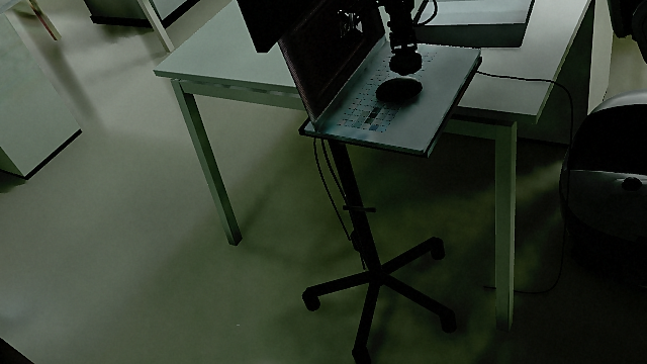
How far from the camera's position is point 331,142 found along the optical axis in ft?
4.78

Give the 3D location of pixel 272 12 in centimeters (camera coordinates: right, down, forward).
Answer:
(-7.7, -25.6, 88.5)

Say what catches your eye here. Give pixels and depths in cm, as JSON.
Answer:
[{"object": "mouse", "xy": [404, 85], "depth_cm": 120.4}]

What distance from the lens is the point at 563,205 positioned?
173.2 cm

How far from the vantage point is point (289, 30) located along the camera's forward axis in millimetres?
1097

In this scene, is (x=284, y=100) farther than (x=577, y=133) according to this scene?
No

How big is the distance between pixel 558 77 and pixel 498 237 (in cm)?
78.1

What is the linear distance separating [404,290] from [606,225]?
1.948 ft

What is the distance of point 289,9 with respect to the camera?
92.4 cm

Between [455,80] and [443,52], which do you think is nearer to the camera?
[455,80]

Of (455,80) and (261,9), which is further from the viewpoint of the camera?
(455,80)

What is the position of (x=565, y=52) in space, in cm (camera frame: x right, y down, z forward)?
(59.2, -31.8, 143.0)

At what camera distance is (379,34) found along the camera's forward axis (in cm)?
137.3

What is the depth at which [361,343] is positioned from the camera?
1.72 meters

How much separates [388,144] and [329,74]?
21.0 centimetres

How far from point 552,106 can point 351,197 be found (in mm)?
963

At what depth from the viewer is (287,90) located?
1638mm

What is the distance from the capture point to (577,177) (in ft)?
5.44
